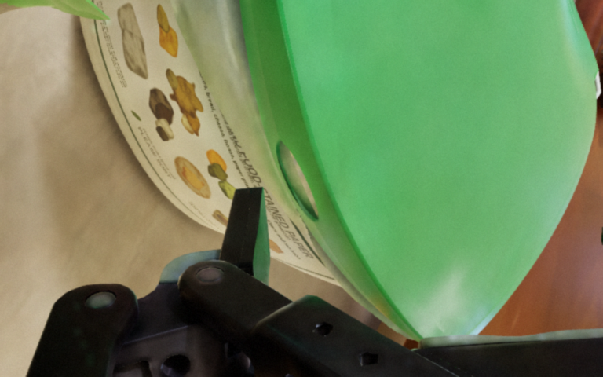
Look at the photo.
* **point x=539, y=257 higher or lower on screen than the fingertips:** lower
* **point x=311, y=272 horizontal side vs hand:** left
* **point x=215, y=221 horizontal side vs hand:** left
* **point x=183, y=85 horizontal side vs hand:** left
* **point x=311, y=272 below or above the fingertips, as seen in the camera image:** below
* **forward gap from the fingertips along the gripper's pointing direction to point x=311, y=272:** 16.4 cm
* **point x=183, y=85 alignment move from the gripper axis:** 9.0 cm left, 1.1 cm down
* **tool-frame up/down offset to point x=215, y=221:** 11.2 cm down
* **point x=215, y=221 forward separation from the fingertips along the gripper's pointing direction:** 20.2 cm
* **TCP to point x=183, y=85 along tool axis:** 15.5 cm
